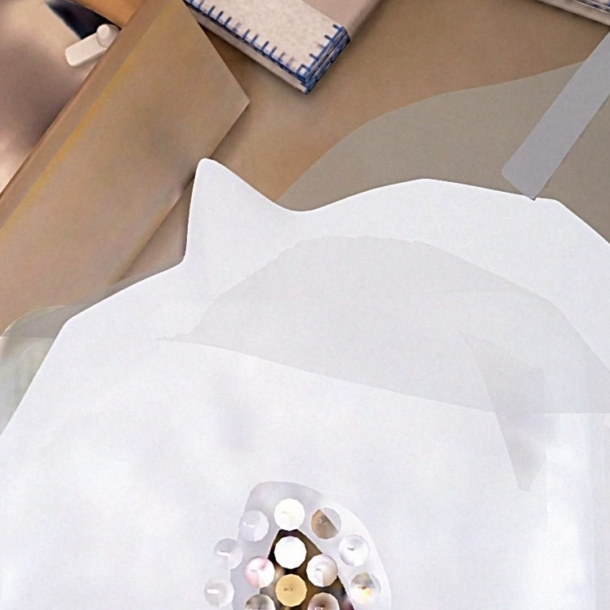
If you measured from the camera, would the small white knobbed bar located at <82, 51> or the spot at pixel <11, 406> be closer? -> spot at pixel <11, 406>
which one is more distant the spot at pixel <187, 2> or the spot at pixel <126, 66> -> spot at pixel <187, 2>
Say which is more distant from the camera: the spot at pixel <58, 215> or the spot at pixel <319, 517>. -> spot at pixel <58, 215>
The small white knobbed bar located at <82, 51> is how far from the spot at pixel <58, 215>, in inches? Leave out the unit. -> 6.8
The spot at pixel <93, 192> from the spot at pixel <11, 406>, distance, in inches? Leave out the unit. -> 15.7
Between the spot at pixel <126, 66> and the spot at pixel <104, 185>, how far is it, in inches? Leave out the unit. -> 4.1
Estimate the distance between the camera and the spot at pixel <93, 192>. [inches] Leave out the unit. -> 37.7
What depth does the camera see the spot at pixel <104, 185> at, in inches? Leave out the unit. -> 38.0
